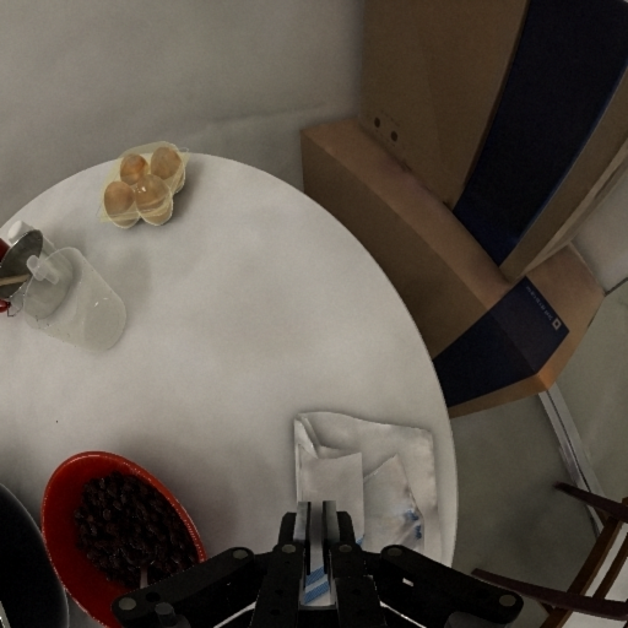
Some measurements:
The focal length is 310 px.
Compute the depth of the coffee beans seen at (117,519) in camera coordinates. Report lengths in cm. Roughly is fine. Approximately 18 cm.
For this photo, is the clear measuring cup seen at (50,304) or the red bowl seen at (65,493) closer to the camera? The red bowl.
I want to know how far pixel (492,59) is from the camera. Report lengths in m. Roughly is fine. Approximately 0.29 m.
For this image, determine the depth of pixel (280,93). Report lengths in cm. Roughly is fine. Approximately 61 cm.
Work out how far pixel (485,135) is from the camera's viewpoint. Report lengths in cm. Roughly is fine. Approximately 39 cm.
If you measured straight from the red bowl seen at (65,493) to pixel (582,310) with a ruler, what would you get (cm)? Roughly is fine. Approximately 85 cm.
